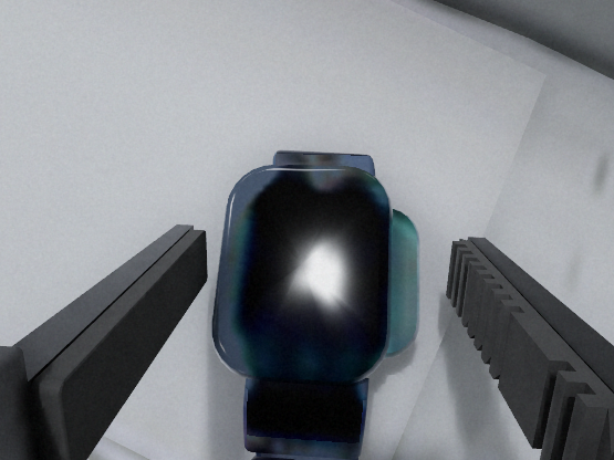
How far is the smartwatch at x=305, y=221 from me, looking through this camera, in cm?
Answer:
Approximately 10.1 centimeters
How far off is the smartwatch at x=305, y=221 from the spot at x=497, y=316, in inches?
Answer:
Approximately 1.8 inches
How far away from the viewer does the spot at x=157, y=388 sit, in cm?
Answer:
Approximately 11.3 centimeters
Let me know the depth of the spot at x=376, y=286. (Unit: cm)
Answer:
Approximately 9.5 centimeters
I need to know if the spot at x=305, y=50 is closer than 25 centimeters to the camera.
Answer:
Yes
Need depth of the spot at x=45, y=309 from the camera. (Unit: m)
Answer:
Approximately 0.118 meters
